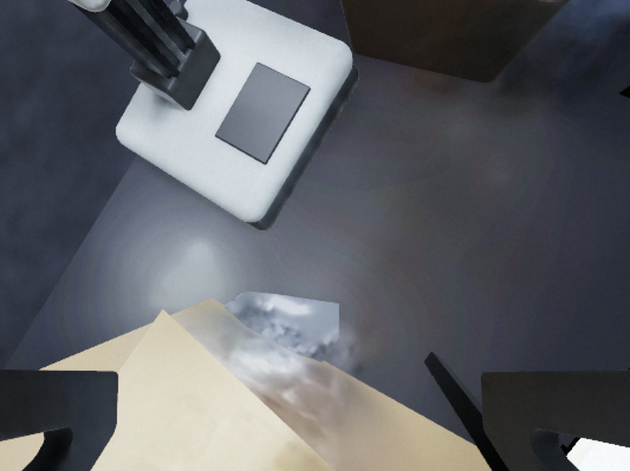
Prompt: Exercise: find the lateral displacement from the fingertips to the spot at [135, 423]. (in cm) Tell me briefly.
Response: Approximately 14.9 centimeters left.

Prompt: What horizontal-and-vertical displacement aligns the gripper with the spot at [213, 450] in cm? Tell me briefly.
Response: 7.4 centimeters left and 13.7 centimeters down, roughly.

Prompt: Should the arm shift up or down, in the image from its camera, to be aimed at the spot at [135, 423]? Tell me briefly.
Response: Looks like down.

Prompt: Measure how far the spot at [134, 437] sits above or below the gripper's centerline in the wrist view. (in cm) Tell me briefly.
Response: I'd say 13.0 centimeters down.

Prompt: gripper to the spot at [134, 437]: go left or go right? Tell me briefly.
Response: Looks like left.

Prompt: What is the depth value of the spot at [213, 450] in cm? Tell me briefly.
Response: Somewhere near 26.0 centimeters.

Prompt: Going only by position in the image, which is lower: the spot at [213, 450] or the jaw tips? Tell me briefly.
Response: In the image, the spot at [213, 450] appears lower than the jaw tips.

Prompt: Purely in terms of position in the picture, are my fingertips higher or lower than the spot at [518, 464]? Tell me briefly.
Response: In the picture, the fingertips appear higher than the spot at [518, 464].

